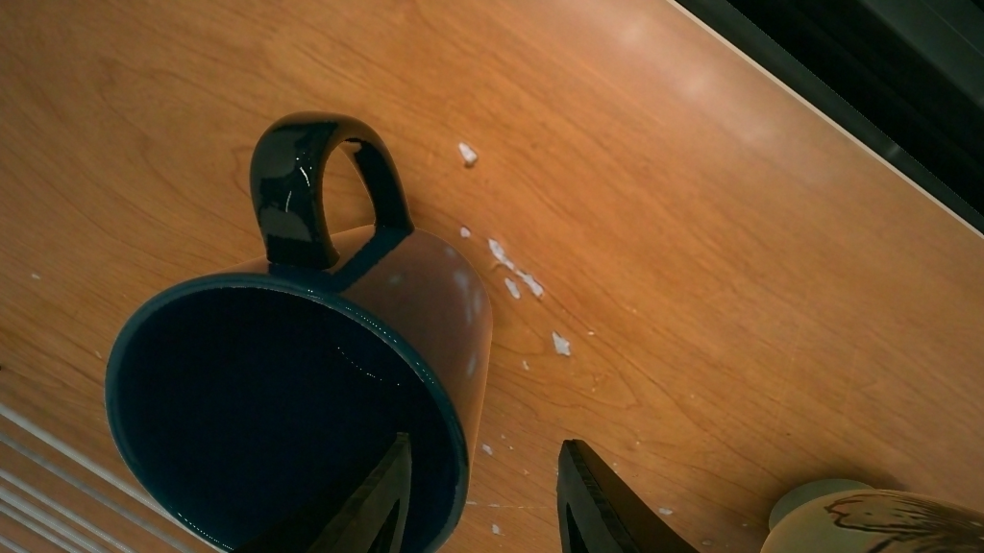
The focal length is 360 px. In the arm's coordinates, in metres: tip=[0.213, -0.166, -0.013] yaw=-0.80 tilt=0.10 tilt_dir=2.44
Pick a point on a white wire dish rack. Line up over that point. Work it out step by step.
White wire dish rack: at (12, 413)
Going straight down, the gripper lands at: (507, 326)
Error right in the image ≈ -0.247 m
Error up in the image ≈ -0.068 m
Image right, in the arm's axes = (cos(yaw), sin(yaw)) = (cos(-0.80), sin(-0.80)) = (0.697, -0.717)
Image up, in the arm's axes = (-sin(yaw), cos(yaw)) = (0.717, 0.697)
Move = error right * image right + error up * image up = -0.247 * (0.697, -0.717) + (-0.068) * (0.717, 0.697) = (-0.221, 0.130) m
New position = tip + move = (0.213, -0.166) + (-0.221, 0.130) = (-0.008, -0.036) m
Distance to move = sqrt((-0.221)^2 + 0.130^2) = 0.256 m
Lined up before moving (within 0.02 m)? 0.256 >= 0.02, so no
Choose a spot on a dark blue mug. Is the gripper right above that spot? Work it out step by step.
Dark blue mug: at (190, 418)
Going straight down, the gripper lands at: (507, 326)
Error right in the image ≈ -0.088 m
Error up in the image ≈ -0.006 m
Image right, in the arm's axes = (cos(yaw), sin(yaw)) = (cos(-0.80), sin(-0.80)) = (0.697, -0.717)
Image up, in the arm's axes = (-sin(yaw), cos(yaw)) = (0.717, 0.697)
Move = error right * image right + error up * image up = -0.088 * (0.697, -0.717) + (-0.006) * (0.717, 0.697) = (-0.066, 0.059) m
New position = tip + move = (0.213, -0.166) + (-0.066, 0.059) = (0.147, -0.107) m
Distance to move = sqrt((-0.066)^2 + 0.059^2) = 0.089 m
Lined up (within 0.02 m)? 0.089 >= 0.02, so no
